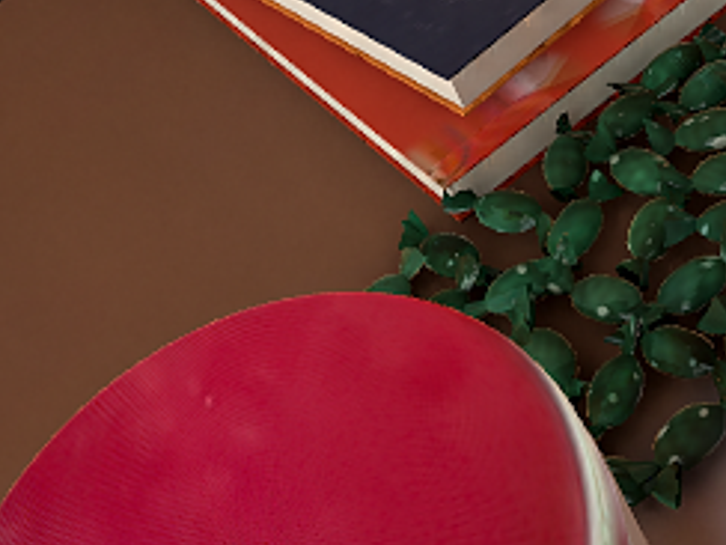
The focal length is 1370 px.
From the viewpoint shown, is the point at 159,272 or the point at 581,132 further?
the point at 159,272

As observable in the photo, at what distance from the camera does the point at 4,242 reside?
62.0cm

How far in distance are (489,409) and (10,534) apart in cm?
8.6

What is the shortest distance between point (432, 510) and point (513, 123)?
320 millimetres

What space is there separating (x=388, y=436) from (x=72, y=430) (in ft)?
0.202

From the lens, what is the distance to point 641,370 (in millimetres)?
441

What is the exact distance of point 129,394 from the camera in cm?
24.9

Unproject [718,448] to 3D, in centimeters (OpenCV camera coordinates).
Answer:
(11.2, 5.5, 42.2)

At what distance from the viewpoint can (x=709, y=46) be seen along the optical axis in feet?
1.668

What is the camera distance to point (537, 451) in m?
0.209

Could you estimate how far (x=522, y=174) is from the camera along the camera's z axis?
1.719 feet

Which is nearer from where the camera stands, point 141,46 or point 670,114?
point 670,114

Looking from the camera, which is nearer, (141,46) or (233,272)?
(233,272)

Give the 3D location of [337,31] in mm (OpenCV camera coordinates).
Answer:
(-10, -100, 573)

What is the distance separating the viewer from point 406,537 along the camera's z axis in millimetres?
209

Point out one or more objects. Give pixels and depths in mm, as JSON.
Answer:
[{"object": "green candy", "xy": [688, 138], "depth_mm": 490}, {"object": "red ledger", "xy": [531, 114], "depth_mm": 512}]

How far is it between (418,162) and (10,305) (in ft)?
0.625

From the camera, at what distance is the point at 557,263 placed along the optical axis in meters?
0.478
